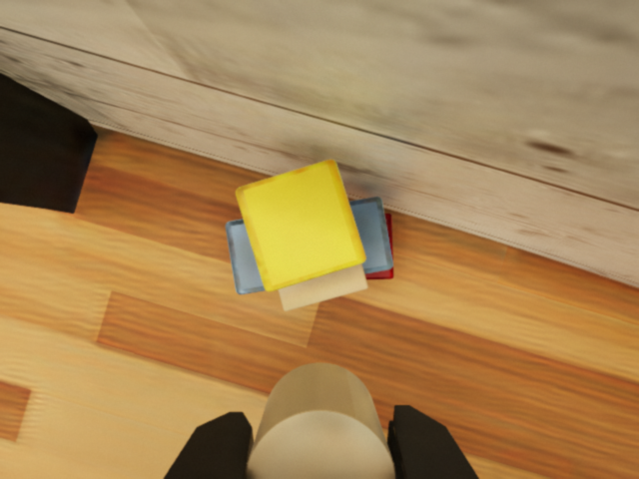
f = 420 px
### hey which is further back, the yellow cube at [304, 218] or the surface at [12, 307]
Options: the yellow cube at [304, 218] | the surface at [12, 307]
the surface at [12, 307]

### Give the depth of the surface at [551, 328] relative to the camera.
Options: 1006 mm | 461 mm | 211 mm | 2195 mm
211 mm

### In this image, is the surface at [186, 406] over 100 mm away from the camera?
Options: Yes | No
Yes

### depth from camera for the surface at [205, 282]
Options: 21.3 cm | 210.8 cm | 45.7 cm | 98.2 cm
21.3 cm

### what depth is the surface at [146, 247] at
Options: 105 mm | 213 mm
213 mm

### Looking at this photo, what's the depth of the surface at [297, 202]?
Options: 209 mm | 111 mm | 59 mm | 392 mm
111 mm

